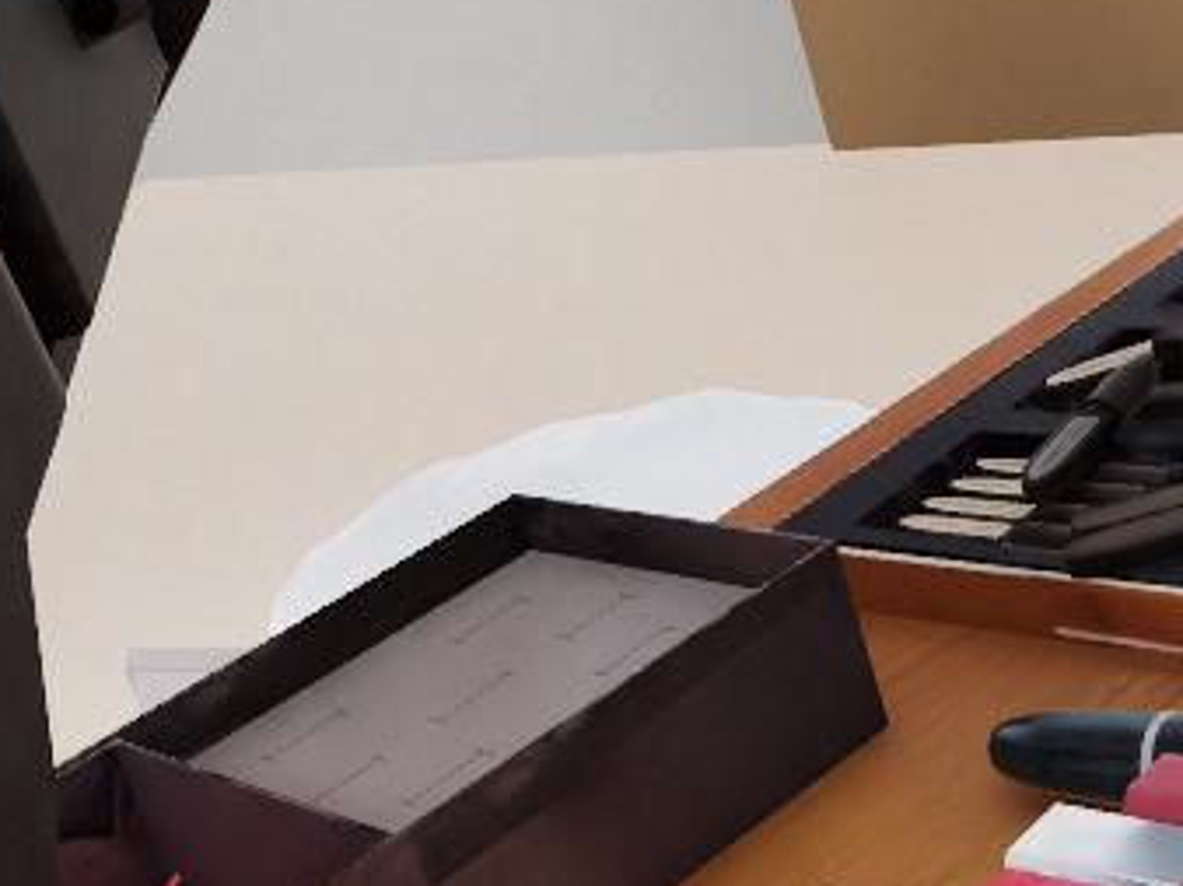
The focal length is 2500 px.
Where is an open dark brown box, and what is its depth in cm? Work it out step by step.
Pixel: (138, 803)
Edge pixels: (144, 710), (885, 710)
Size in pixels = 885 - 144 = 741 px
Real size ~ 17.3 cm
Depth = focal length * real size / size in pixels = 2500 * 17.3 / 741 = 58.4 cm
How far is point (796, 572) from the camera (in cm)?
55.3
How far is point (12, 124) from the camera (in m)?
0.366
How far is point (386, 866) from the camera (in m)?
0.485
